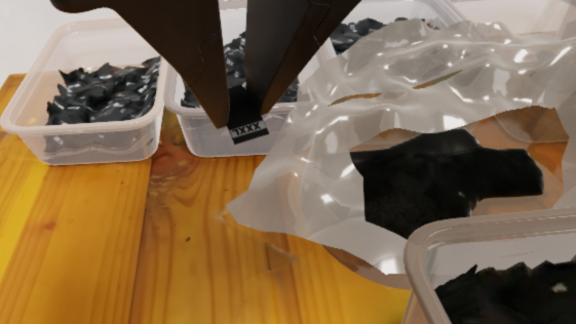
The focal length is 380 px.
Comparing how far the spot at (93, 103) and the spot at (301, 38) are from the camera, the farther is the spot at (93, 103).
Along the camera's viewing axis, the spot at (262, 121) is 134 mm out.
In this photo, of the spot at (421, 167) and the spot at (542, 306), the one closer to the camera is the spot at (542, 306).
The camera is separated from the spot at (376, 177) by 244 mm.
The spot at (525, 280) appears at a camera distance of 185 mm.
